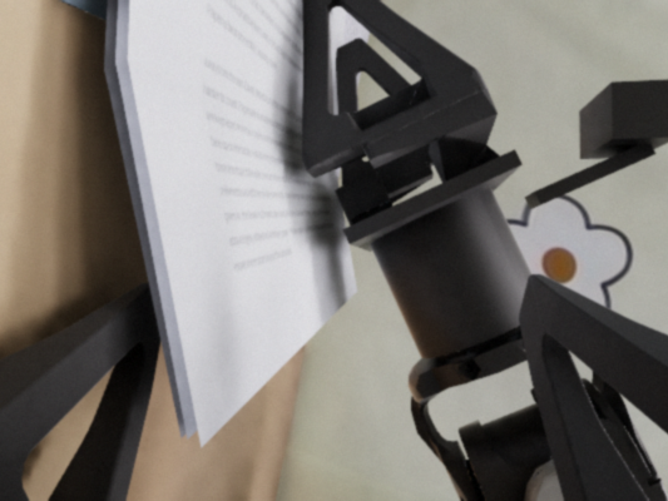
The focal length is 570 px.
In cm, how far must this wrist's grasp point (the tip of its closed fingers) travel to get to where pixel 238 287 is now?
2.6

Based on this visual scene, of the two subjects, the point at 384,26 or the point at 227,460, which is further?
the point at 227,460

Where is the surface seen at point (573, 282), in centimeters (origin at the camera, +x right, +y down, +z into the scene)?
(15.3, 2.0, 36.6)

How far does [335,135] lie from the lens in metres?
0.20

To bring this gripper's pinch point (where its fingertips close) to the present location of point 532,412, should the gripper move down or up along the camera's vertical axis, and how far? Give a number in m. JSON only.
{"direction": "down", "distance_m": 0.055}

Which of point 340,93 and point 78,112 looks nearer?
point 78,112

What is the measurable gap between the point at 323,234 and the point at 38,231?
0.15 m

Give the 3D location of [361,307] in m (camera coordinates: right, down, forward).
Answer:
(0.019, 0.040, 0.394)

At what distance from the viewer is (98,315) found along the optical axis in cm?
11.2

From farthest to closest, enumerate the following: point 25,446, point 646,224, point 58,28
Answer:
point 646,224, point 58,28, point 25,446

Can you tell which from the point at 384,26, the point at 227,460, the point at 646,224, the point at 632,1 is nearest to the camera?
the point at 384,26

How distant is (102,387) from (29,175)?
0.202 feet

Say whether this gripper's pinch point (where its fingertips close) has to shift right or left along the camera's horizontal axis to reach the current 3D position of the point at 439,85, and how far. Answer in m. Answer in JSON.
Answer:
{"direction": "right", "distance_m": 0.034}

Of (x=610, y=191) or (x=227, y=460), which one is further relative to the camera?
(x=610, y=191)

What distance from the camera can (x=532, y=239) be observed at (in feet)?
1.24

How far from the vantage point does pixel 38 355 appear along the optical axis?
9.3 centimetres

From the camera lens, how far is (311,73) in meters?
0.21

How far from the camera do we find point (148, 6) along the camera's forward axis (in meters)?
0.11

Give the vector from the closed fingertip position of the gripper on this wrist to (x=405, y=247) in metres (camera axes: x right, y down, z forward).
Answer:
(0.027, -0.013, 0.087)

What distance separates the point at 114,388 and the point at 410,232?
13.2cm

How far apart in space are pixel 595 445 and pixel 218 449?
0.17 m

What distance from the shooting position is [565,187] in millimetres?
231

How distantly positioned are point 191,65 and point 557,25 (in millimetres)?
362

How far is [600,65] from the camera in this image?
0.40 m

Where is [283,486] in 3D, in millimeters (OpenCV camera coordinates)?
(-33, 156, 375)

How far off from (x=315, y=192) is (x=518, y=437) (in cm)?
13.1

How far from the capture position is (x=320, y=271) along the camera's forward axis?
23.3 centimetres
